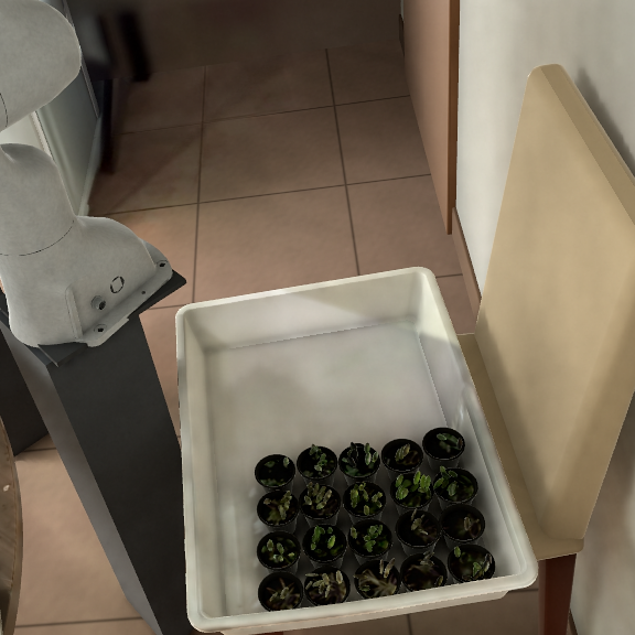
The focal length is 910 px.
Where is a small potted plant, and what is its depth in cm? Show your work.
Position in the image: (416, 530)
Endpoints: (397, 534), (440, 528)
Size in the image = sqrt((440 - 397)^2 + (534 - 528)^2) = 43 px
Physical size: about 5.5 cm
Distance from the camera = focal length * physical size / size in the image = 910 * 5.5 / 43 = 116.4 cm
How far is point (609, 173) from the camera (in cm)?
95.2
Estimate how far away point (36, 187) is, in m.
1.014
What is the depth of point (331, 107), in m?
2.869
